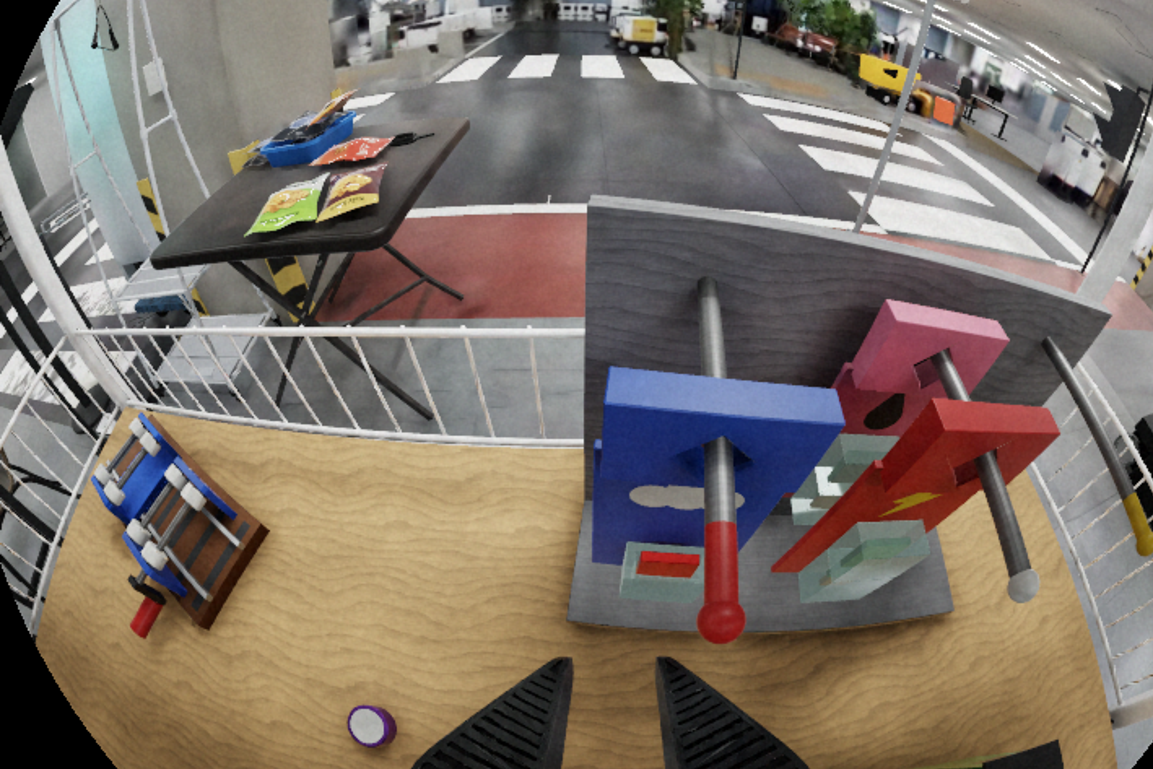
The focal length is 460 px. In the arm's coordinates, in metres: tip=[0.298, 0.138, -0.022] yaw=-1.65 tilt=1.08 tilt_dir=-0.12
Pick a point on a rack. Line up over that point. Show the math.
Rack: pixel (1092, 285)
Spot straight below the gripper: (605, 678)
Gap right in the image ≈ 0.289 m
Gap up in the image ≈ 0.137 m
Image right, in the arm's axes = (cos(yaw), sin(yaw)) = (cos(-1.65), sin(-1.65)) = (-0.079, -0.997)
Image up, in the arm's axes = (-sin(yaw), cos(yaw)) = (0.997, -0.079)
Move = gap right * image right + gap up * image up = 0.289 * (-0.079, -0.997) + 0.137 * (0.997, -0.079) = (0.114, -0.299) m
New position = tip + move = (0.298, 0.138) + (0.114, -0.299) = (0.412, -0.161) m
Distance to move = sqrt(0.114^2 + (-0.299)^2) = 0.320 m
Lined up to begin with (within 0.02 m)? 0.320 >= 0.02, so no
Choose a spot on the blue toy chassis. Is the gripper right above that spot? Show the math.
Blue toy chassis: pixel (148, 482)
Spot straight below the gripper: (605, 678)
Gap right in the image ≈ -0.262 m
Gap up in the image ≈ 0.038 m
Image right, in the arm's axes = (cos(yaw), sin(yaw)) = (cos(-1.65), sin(-1.65)) = (-0.079, -0.997)
Image up, in the arm's axes = (-sin(yaw), cos(yaw)) = (0.997, -0.079)
Move = gap right * image right + gap up * image up = -0.262 * (-0.079, -0.997) + 0.038 * (0.997, -0.079) = (0.059, 0.258) m
New position = tip + move = (0.298, 0.138) + (0.059, 0.258) = (0.357, 0.396) m
Distance to move = sqrt(0.059^2 + 0.258^2) = 0.265 m
Lined up (within 0.02 m)? 0.265 >= 0.02, so no
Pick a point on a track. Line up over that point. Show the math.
Track: pixel (204, 532)
Spot straight below the gripper: (605, 678)
Gap right in the image ≈ -0.207 m
Gap up in the image ≈ 0.026 m
Image right, in the arm's axes = (cos(yaw), sin(yaw)) = (cos(-1.65), sin(-1.65)) = (-0.079, -0.997)
Image up, in the arm's axes = (-sin(yaw), cos(yaw)) = (0.997, -0.079)
Move = gap right * image right + gap up * image up = -0.207 * (-0.079, -0.997) + 0.026 * (0.997, -0.079) = (0.042, 0.204) m
New position = tip + move = (0.298, 0.138) + (0.042, 0.204) = (0.340, 0.342) m
Distance to move = sqrt(0.042^2 + 0.204^2) = 0.208 m
Lined up to begin with (within 0.02 m)? 0.208 >= 0.02, so no
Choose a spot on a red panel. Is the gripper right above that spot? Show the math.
Red panel: pixel (890, 516)
Spot straight below the gripper: (605, 678)
Gap right in the image ≈ 0.074 m
Gap up in the image ≈ 0.029 m
Image right, in the arm's axes = (cos(yaw), sin(yaw)) = (cos(-1.65), sin(-1.65)) = (-0.079, -0.997)
Image up, in the arm's axes = (-sin(yaw), cos(yaw)) = (0.997, -0.079)
Move = gap right * image right + gap up * image up = 0.074 * (-0.079, -0.997) + 0.029 * (0.997, -0.079) = (0.023, -0.076) m
New position = tip + move = (0.298, 0.138) + (0.023, -0.076) = (0.321, 0.062) m
Distance to move = sqrt(0.023^2 + (-0.076)^2) = 0.079 m
Lined up (within 0.02 m)? 0.079 >= 0.02, so no
